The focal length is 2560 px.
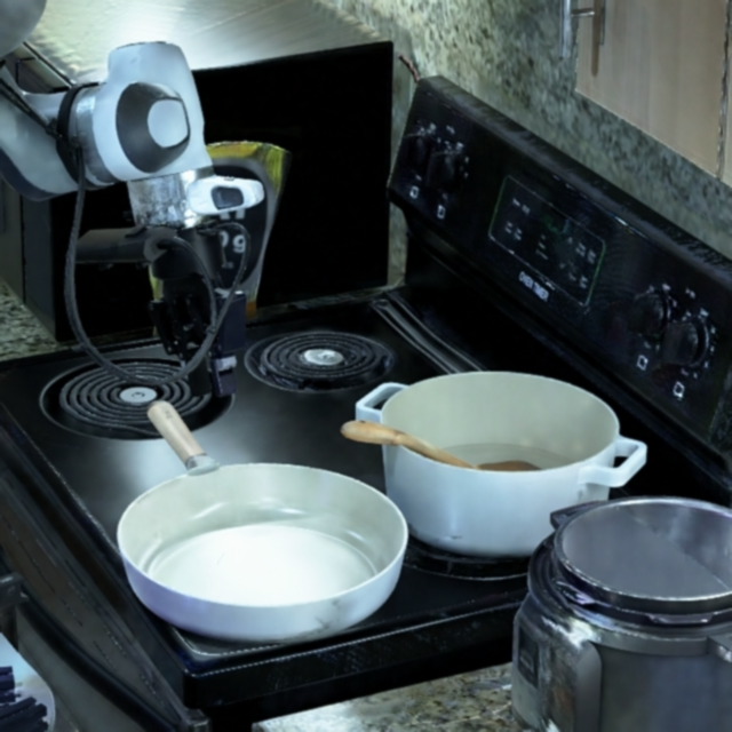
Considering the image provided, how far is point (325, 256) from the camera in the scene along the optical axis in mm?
3333

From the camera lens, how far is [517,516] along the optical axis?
2.56m

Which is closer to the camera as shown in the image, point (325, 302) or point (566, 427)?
point (566, 427)

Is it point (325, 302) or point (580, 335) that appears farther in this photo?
point (325, 302)

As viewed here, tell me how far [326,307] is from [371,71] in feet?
1.03

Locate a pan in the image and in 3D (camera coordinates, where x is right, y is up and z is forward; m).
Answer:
(309, 556), at (-0.057, -0.193, 2.594)

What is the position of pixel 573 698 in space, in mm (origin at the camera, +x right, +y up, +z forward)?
(183, -293, 2260)

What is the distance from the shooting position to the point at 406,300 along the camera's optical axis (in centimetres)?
319.4

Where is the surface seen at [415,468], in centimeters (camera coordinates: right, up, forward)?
(5.0, -10.3, 257.2)

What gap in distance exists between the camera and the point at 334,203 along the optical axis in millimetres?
3309

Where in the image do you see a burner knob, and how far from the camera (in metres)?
[641,315], 2.633 metres

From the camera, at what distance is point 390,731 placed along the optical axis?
242.4 centimetres

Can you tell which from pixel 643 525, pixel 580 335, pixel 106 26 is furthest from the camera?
pixel 106 26

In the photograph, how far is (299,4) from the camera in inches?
134.50

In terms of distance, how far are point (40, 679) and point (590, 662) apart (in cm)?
53.3

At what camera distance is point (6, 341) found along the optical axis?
325.8 cm

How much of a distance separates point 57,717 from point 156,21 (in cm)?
125.1

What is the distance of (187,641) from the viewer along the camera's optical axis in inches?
97.02

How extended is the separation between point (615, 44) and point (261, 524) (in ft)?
2.27
